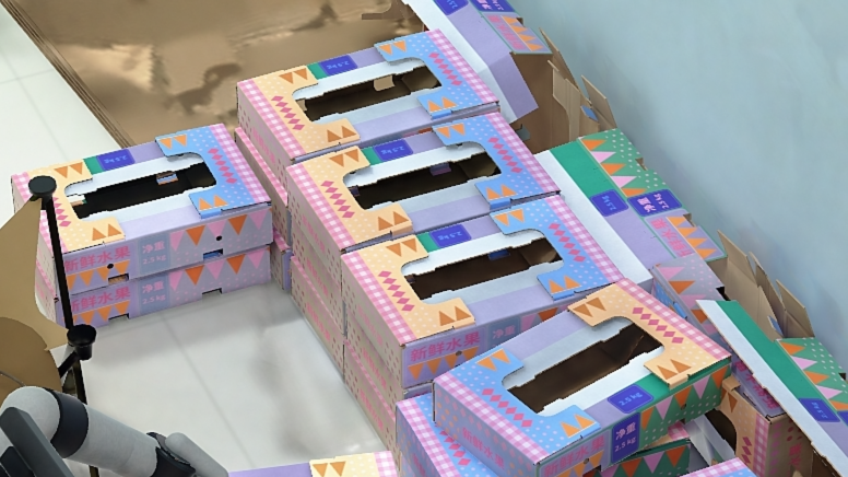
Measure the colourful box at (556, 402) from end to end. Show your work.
True span ≈ 41.4 cm
Edge pixels: (468, 452), (693, 326)
Span in the image = √((693 − 468)² + (452 − 326)²) = 258 px
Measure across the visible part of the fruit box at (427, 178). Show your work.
True span ≈ 41.0 cm
Edge pixels: (302, 231), (521, 140)
Span in the image = √((521 − 302)² + (231 − 140)²) = 237 px
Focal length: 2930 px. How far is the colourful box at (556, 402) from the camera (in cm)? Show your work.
Depth = focal length × true span ÷ span in the image = 2930 × 41.4 ÷ 258 = 470.2 cm
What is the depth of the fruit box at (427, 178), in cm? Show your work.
Depth = focal length × true span ÷ span in the image = 2930 × 41.0 ÷ 237 = 506.9 cm
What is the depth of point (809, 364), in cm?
456.3
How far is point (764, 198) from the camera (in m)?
4.807
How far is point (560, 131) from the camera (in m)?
5.313
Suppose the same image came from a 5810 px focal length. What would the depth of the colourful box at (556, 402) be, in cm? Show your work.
Depth = focal length × true span ÷ span in the image = 5810 × 41.4 ÷ 258 = 932.3 cm
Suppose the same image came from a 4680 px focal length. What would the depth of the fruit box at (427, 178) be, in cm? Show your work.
Depth = focal length × true span ÷ span in the image = 4680 × 41.0 ÷ 237 = 809.6 cm
